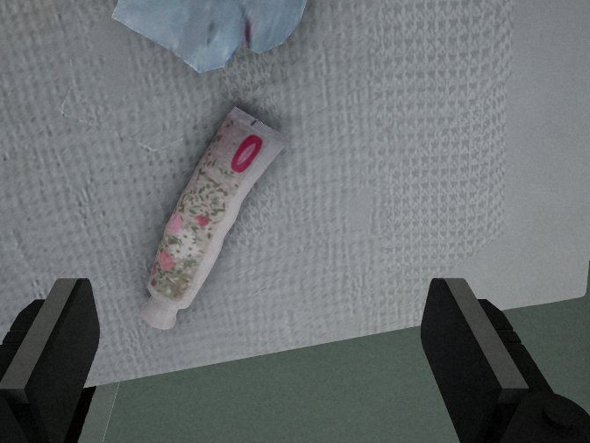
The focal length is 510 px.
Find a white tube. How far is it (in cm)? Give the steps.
Location: (218, 206)
Endpoints: (153, 299), (262, 122)
Span in pixels = √((262 - 153)² + (299 - 122)²) = 208 px
Real span ≈ 16.1 cm
Depth = focal length · real span / span in pixels = 510 · 16.1 / 208 = 39.5 cm
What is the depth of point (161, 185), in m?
0.388
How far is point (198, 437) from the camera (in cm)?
148.1
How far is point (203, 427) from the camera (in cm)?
146.3
